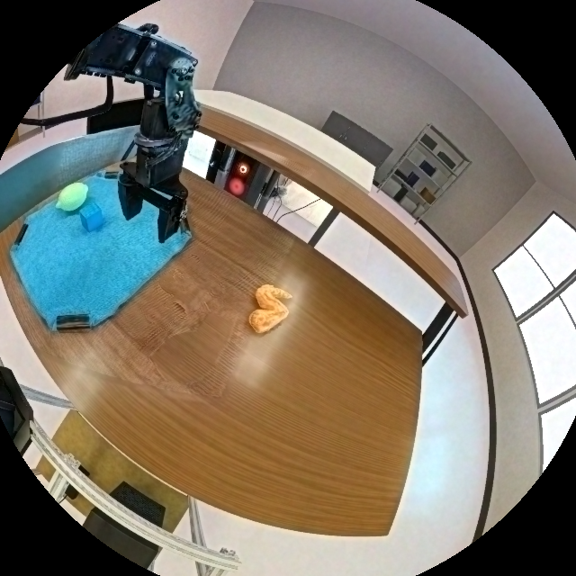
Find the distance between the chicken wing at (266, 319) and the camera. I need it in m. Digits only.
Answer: 0.26
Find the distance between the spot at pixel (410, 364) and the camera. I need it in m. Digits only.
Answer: 0.35
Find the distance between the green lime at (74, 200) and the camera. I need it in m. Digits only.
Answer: 0.20
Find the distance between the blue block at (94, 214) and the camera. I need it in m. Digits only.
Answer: 0.21
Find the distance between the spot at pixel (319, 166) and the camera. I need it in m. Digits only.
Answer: 0.35
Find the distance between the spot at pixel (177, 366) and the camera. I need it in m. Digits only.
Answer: 0.20
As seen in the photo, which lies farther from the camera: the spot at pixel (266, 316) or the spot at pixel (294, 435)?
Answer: spot at pixel (266, 316)
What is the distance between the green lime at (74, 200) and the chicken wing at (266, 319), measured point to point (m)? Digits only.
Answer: 0.36
